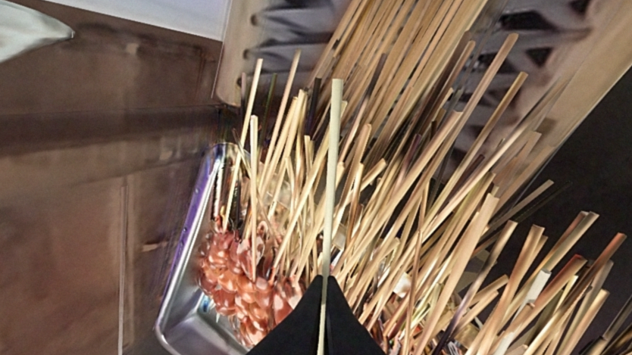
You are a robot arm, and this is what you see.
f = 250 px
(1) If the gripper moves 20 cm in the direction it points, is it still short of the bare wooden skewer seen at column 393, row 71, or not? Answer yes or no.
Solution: No
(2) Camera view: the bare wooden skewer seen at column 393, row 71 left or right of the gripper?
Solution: Right
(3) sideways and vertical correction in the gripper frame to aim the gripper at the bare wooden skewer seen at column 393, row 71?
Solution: Right by 4.2 cm / up by 9.3 cm
